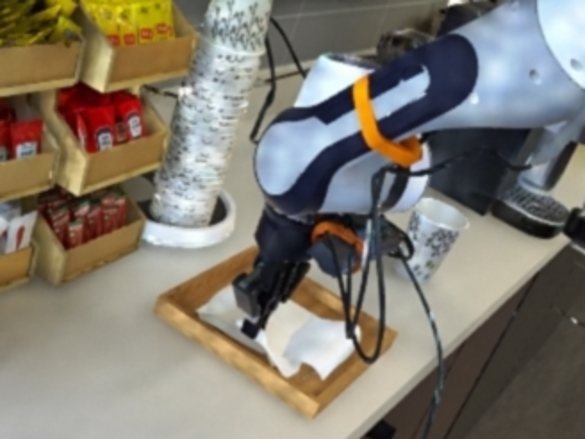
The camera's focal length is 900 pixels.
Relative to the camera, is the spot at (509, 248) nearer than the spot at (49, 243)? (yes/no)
no
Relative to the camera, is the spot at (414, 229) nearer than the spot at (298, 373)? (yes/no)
no
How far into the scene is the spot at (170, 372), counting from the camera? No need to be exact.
101 centimetres
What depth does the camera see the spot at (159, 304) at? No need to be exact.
109 centimetres
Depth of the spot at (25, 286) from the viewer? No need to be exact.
106 centimetres
